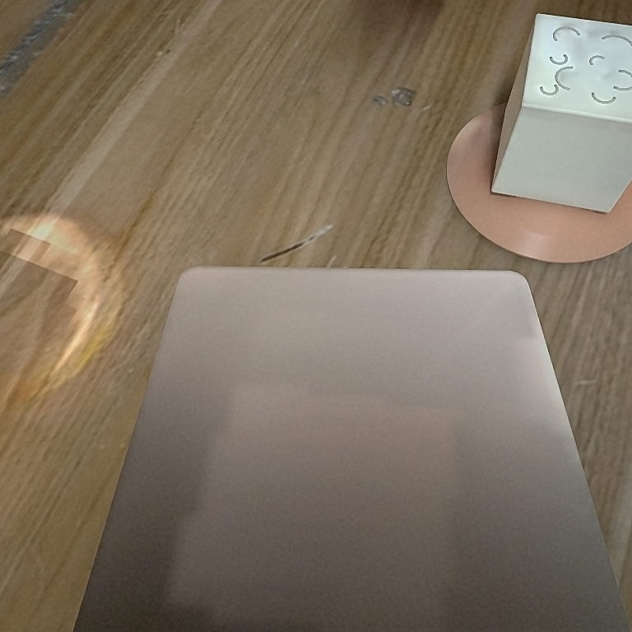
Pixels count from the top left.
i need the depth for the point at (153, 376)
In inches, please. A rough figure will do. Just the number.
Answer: 4
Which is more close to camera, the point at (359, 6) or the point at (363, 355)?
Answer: point at (363, 355)
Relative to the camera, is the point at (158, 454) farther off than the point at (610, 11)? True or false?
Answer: False
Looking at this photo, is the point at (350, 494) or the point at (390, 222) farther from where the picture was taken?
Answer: point at (390, 222)
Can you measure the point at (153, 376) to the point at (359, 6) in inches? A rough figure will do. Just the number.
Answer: 13
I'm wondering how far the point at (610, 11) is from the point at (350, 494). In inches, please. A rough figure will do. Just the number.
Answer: 14
